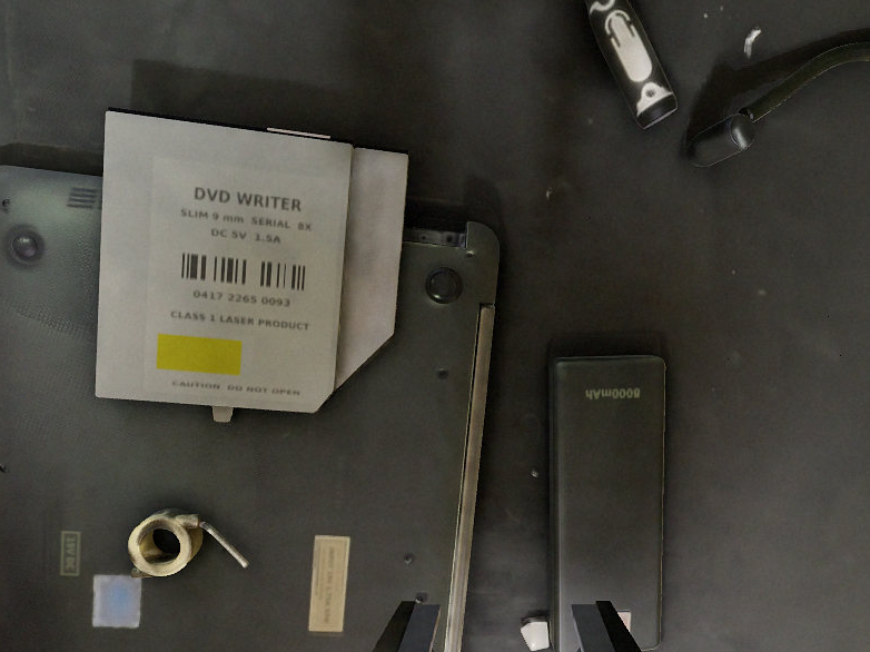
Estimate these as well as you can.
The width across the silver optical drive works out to 0.129 meters.
